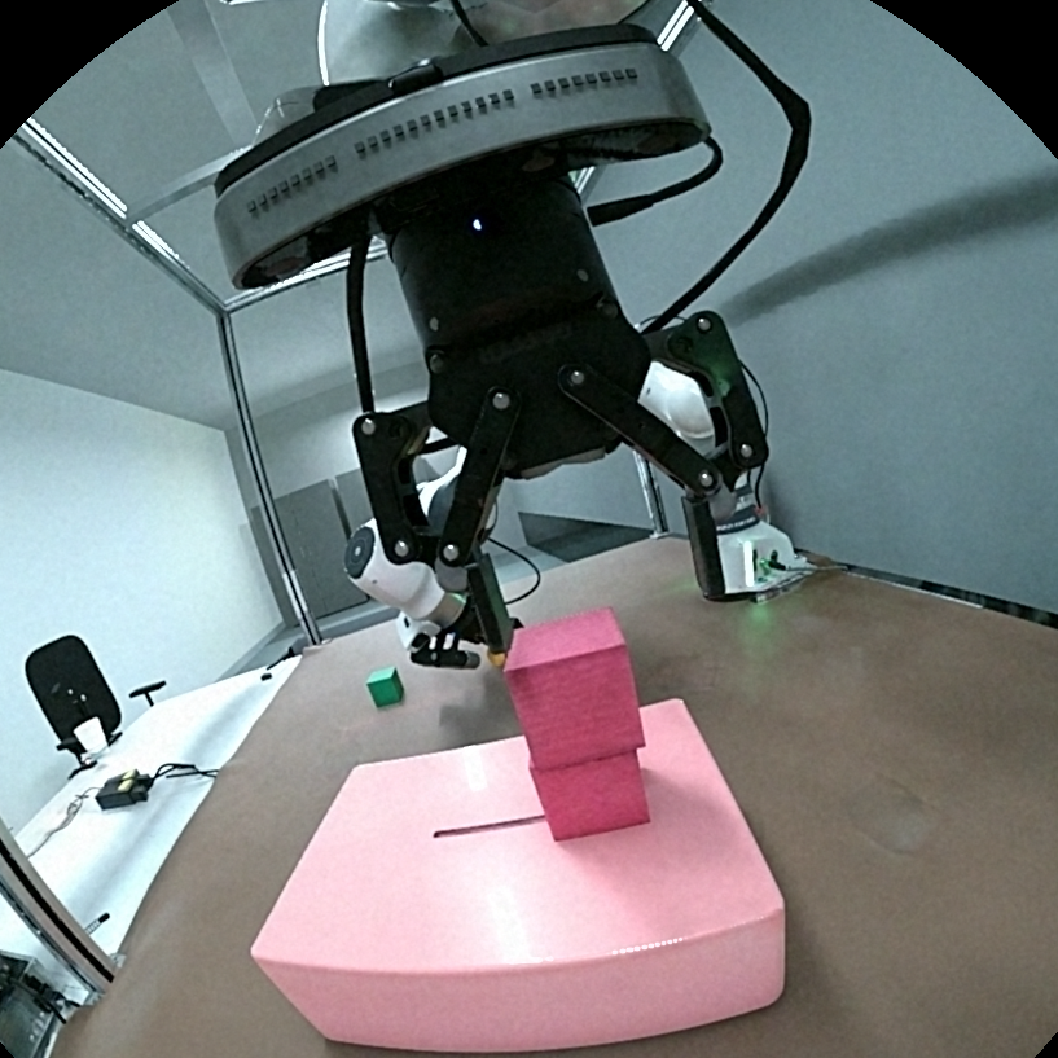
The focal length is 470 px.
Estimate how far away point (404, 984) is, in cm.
18.6
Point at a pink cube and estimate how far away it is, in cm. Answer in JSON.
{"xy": [544, 677], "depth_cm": 22.4}
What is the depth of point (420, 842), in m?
0.286
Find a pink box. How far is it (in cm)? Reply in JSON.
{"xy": [562, 956], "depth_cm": 17.8}
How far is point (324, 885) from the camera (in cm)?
25.7
